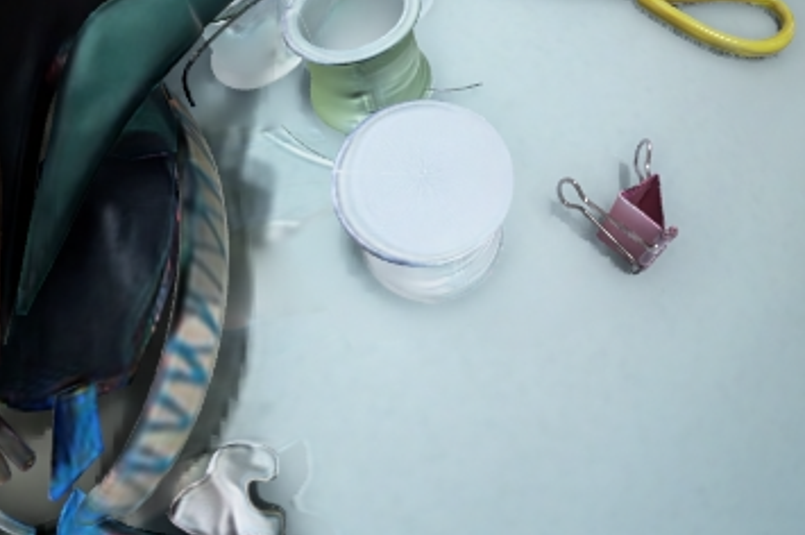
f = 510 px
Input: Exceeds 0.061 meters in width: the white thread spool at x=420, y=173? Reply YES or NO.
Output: NO
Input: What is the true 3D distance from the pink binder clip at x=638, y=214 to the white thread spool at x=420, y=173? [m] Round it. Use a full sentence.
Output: The Euclidean distance from the pink binder clip at x=638, y=214 to the white thread spool at x=420, y=173 measures 0.06 meters.
